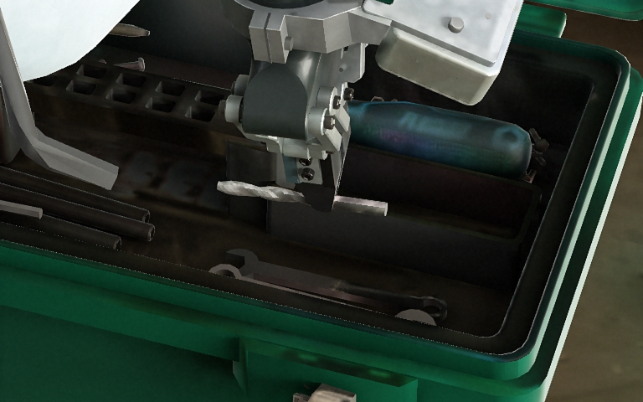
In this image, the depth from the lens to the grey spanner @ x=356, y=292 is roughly 97.1 cm.
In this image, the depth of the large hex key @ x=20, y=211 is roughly 98.9 cm.
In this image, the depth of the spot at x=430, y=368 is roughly 89.1 cm.
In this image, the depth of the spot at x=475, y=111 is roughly 106.0 cm.
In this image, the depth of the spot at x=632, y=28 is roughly 137.4 cm.
